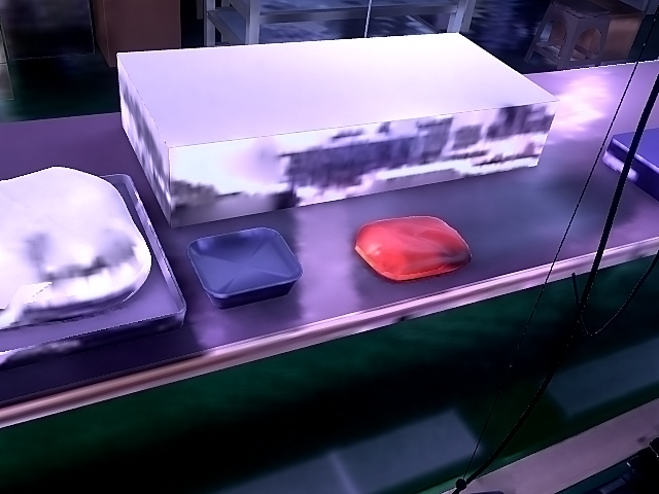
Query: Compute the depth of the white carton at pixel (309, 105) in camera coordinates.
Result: That's 30.2 in.
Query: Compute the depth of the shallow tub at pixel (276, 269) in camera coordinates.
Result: That's 25.7 in.
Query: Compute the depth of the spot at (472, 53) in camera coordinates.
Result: That's 38.1 in.
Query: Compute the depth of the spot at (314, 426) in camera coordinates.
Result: That's 45.4 in.
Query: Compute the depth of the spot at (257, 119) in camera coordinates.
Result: That's 28.5 in.
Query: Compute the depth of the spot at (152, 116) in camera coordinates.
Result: That's 27.6 in.
